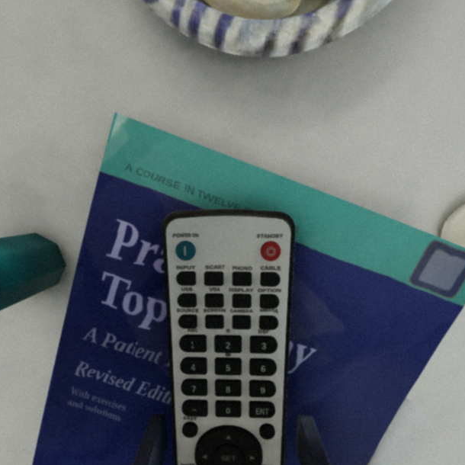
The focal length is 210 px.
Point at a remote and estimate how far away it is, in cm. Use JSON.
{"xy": [234, 284], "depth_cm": 7.8}
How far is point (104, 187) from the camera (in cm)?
9.3
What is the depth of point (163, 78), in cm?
12.3
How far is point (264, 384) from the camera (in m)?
0.09
